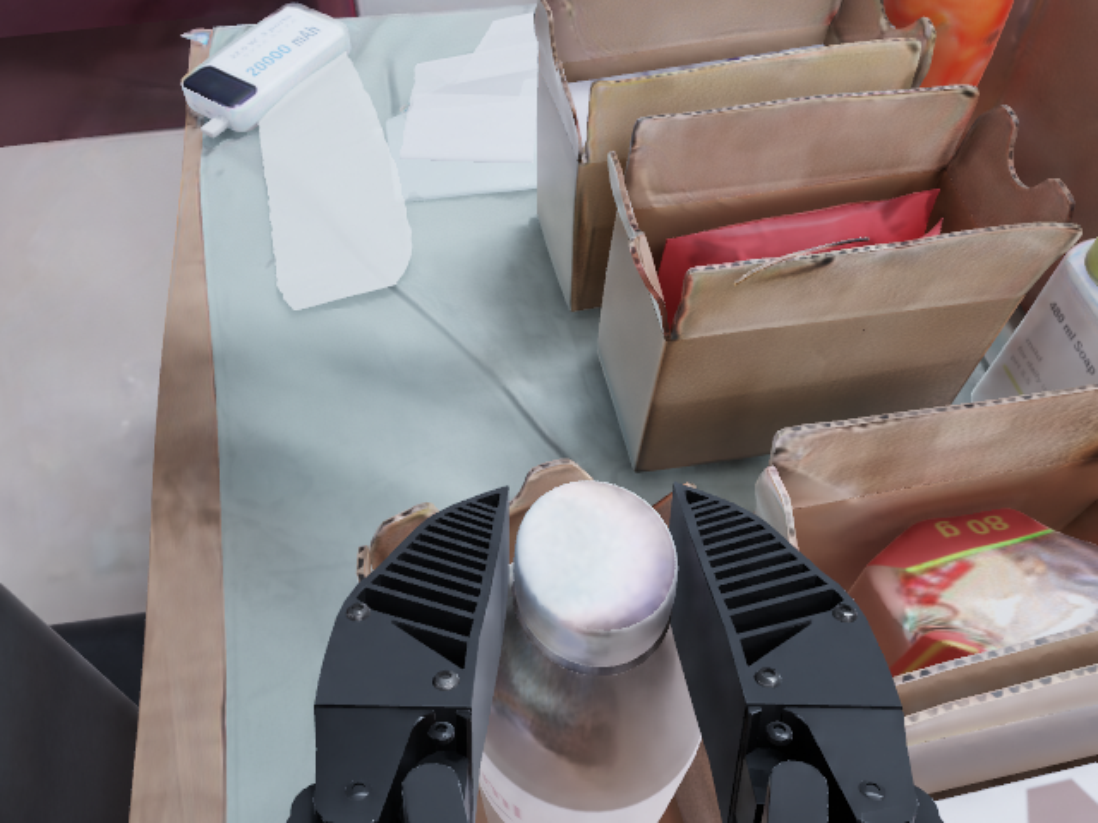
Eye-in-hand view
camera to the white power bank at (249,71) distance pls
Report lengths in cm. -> That's 80 cm.
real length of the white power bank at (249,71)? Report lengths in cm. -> 15 cm or so.
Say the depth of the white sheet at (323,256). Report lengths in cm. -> The white sheet at (323,256) sits about 71 cm away.
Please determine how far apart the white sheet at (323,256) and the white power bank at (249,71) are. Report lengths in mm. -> Around 209 mm, point to point.
